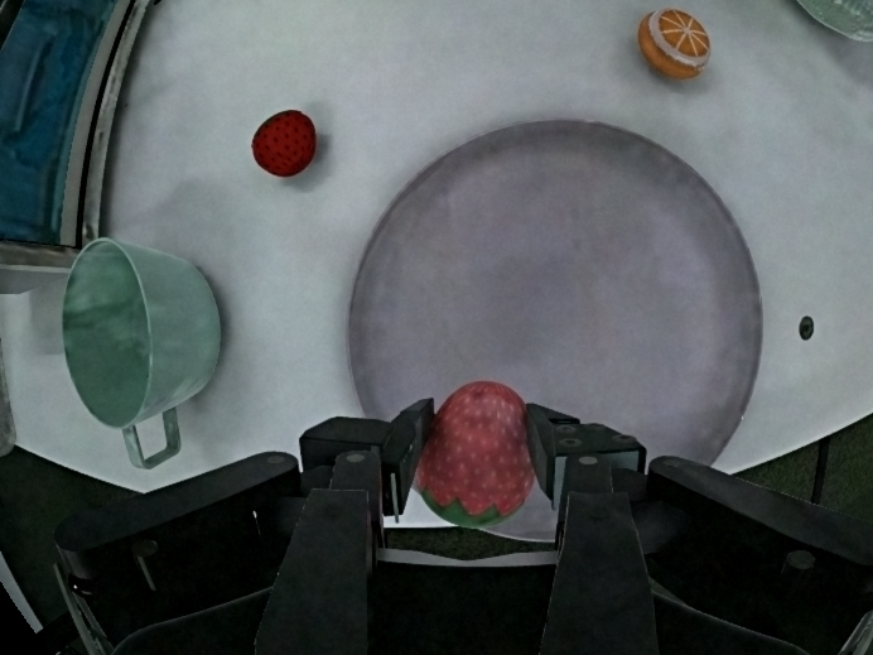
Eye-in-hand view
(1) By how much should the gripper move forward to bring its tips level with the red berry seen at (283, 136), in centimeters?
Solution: Around 4.4 centimeters to go.
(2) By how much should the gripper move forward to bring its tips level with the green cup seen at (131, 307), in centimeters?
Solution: Around 7.2 centimeters to go.
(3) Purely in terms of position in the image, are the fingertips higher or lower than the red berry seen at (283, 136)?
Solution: In the image, the fingertips appear lower than the red berry seen at (283, 136).
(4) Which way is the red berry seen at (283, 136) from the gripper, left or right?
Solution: I'm going with left.
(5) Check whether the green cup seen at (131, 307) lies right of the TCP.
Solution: no
